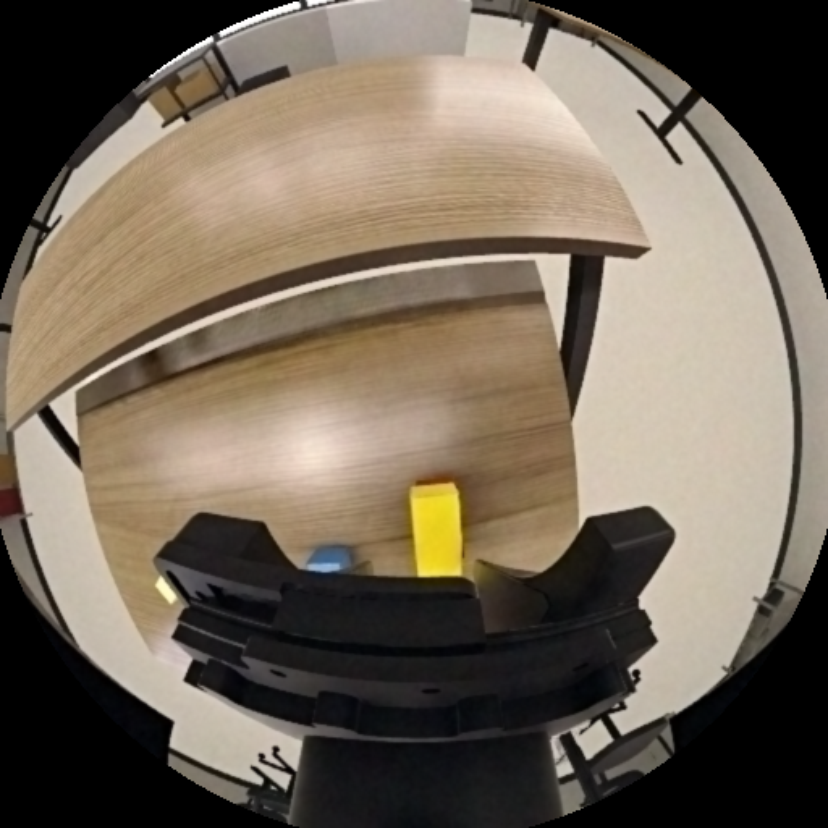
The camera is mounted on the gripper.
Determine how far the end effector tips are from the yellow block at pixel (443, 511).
1.5 inches.
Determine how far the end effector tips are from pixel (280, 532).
6.0 inches.
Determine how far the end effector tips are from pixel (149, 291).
8.2 inches.
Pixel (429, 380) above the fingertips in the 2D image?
Yes.
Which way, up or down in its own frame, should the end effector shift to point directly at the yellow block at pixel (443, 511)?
Up.
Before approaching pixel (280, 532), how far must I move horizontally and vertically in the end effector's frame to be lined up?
4.9 inches left, 2.0 inches down.
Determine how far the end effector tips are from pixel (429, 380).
5.5 inches.
